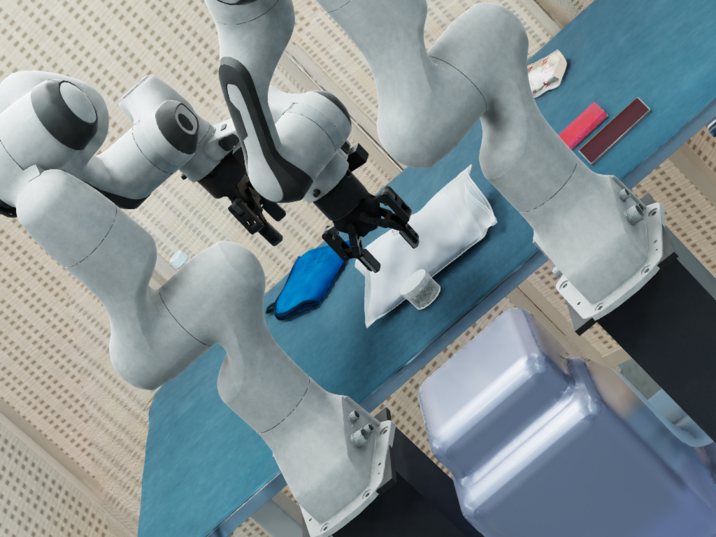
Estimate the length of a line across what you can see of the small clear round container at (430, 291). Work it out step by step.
Real size ~ 5.1 cm
Edge pixels: (414, 306), (437, 283)
Apparent size = sqrt((437 - 414)**2 + (306 - 283)**2) = 33 px
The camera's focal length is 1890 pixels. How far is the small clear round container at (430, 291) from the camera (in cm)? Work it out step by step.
Depth = focal length * real size / apparent size = 1890 * 5.1 / 33 = 292.1 cm
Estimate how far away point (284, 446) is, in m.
2.677
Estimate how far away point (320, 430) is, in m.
2.659
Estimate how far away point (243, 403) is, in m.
2.655
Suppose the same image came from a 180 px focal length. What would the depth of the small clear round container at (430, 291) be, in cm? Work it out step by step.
Depth = focal length * real size / apparent size = 180 * 5.1 / 33 = 27.8 cm
